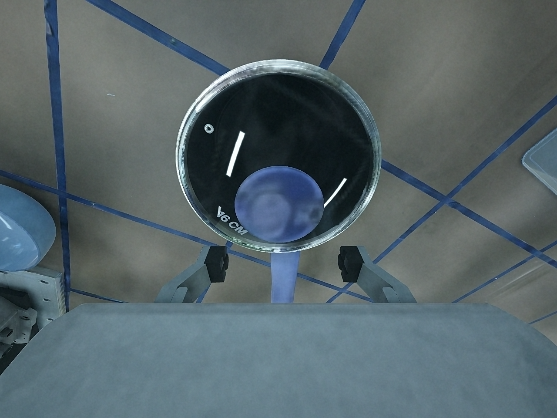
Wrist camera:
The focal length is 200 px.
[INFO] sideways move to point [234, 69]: 31 mm left
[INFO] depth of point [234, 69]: 131 mm
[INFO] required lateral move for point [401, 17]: Right
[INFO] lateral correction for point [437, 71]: Right
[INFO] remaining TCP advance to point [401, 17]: 150 mm
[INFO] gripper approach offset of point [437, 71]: 151 mm
